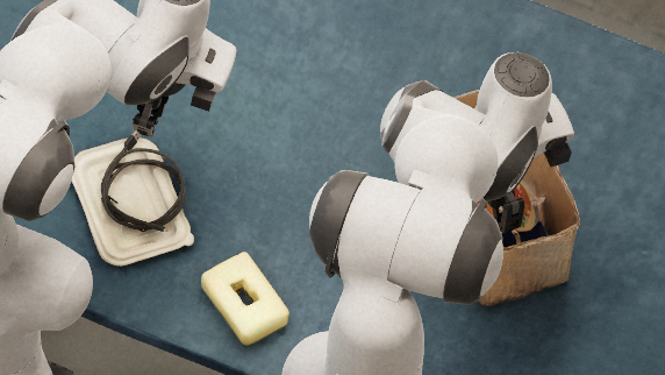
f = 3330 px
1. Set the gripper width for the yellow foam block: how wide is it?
approx. 0.08 m
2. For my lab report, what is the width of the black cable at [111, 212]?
approx. 0.12 m
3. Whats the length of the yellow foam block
approx. 0.12 m
